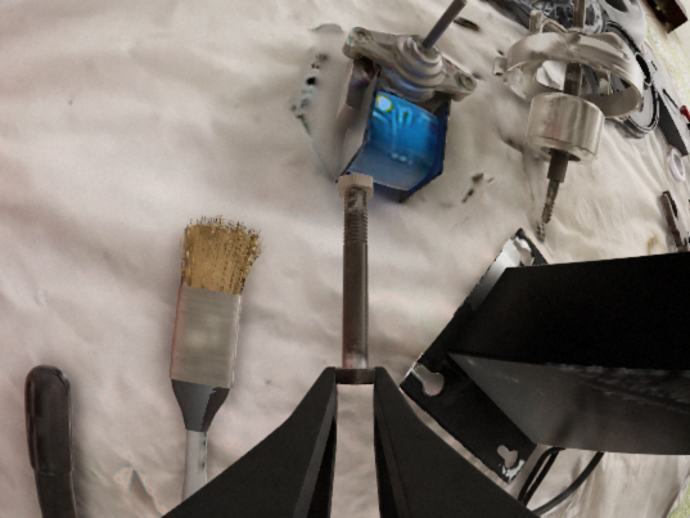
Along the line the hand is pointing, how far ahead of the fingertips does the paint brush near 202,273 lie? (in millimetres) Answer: 29mm.
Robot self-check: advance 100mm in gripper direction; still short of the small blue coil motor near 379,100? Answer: No.
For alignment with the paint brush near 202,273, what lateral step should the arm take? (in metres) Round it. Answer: 0.06m to the left.
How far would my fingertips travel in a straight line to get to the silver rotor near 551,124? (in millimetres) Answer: 157mm.
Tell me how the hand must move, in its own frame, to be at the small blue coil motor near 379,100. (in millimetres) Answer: 9mm to the right, 80mm up, 63mm forward.
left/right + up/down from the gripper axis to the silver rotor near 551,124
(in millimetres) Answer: 102mm to the right, 74mm up.
